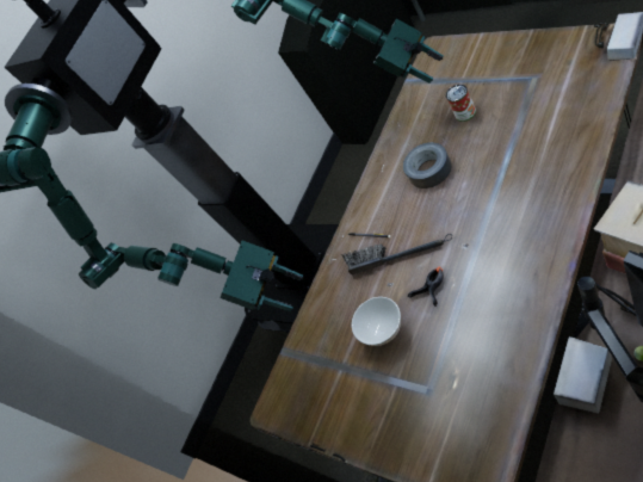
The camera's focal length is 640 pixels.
### I need the actual distance from the duct tape roll seen at column 436, row 179 to the spot at column 444, row 273, not the on-screen one. Round it.
~0.3 m

### Camera-to-white power adapter box seen at column 630, row 24 range? Round it.
~1.9 m

### How far from the camera would you say the duct tape roll seen at column 436, row 179 is? Round it.
~1.9 m

### Measured from the camera, is the brush seen at column 358, row 264 farther than the spot at column 603, row 364? True or false?
True

### i need the depth for the white bowl seen at column 368, row 322
Round it.
~1.8 m

### How much distance separates the camera from the spot at column 508, row 443? Round it.
~1.5 m

### What's the depth to the spot at column 356, row 210? Round it.
~2.1 m

### Is the spot at column 401, row 267 less than 0.8 m away from where the picture was taken? True or false?
False

